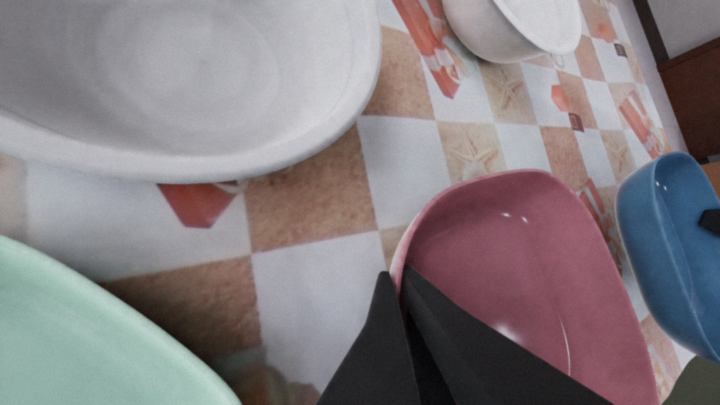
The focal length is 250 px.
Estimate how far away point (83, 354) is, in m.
0.08
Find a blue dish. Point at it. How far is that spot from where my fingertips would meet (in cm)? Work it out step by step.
Where the fingertips would meet: pixel (393, 282), depth ≈ 8.8 cm
Blue dish: pixel (675, 269), depth ≈ 14.5 cm
Forward = object depth - fingertip depth = 14.5 - 8.8 = 5.7 cm
Right of the fingertips ≈ 17.5 cm
Down from the fingertips ≈ 1.1 cm
Total distance = sqrt(forward^2 + right^2 + down^2) = sqrt(5.7^2 + 17.5^2 + 1.1^2) = 18.4 cm
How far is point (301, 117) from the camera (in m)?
0.11
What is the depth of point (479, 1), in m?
0.16
